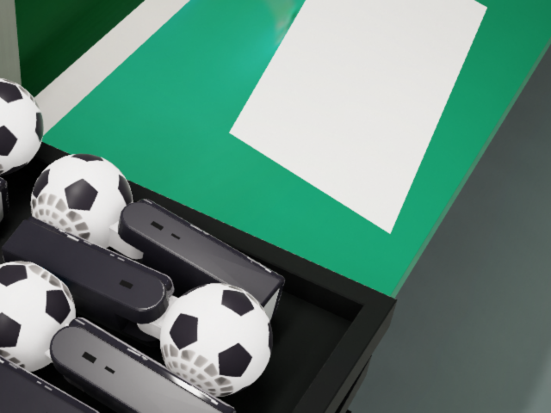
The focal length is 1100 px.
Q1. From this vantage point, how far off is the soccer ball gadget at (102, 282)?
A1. Roughly 64.4 centimeters.

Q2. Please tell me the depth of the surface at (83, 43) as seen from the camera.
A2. Roughly 112.3 centimeters.

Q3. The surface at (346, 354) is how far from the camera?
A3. Roughly 66.5 centimeters.

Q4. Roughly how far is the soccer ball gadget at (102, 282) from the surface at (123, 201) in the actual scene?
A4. Roughly 7.3 centimeters.

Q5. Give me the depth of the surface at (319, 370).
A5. Roughly 68.0 centimeters.

